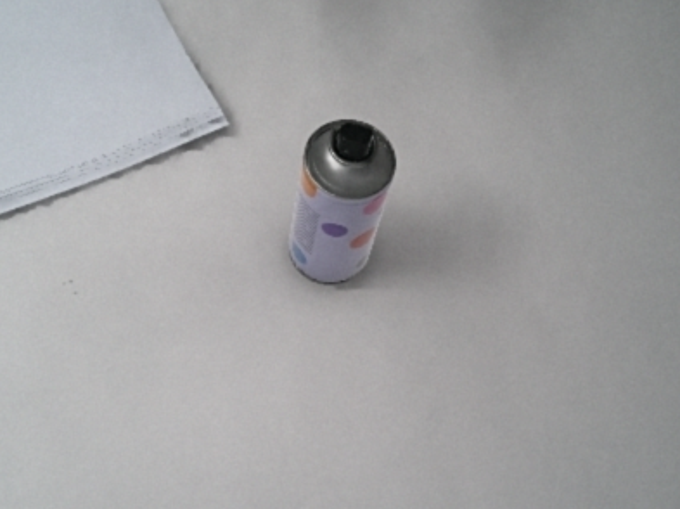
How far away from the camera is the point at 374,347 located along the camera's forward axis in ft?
2.651

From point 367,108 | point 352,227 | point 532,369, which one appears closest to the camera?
point 352,227

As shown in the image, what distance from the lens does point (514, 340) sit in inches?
32.41

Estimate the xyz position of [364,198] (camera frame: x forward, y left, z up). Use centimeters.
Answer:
(70.8, -1.5, 3.5)

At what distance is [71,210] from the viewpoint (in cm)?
82.8

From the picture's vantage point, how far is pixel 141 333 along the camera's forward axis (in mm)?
792

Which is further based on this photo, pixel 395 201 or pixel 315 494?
pixel 395 201

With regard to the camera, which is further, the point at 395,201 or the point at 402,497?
the point at 395,201

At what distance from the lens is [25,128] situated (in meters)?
0.844

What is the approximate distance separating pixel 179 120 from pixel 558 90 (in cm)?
31.1

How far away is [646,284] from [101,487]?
42.4 centimetres

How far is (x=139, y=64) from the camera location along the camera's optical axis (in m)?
0.879

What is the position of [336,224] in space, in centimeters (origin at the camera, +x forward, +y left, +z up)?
(73.7, 0.2, 2.0)

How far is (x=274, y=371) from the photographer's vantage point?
791 millimetres

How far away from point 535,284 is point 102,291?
0.317m

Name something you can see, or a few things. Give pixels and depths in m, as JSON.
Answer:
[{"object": "spray can", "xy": [334, 212], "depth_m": 0.723}]

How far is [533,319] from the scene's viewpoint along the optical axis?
32.76 inches

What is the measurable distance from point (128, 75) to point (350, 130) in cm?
25.5
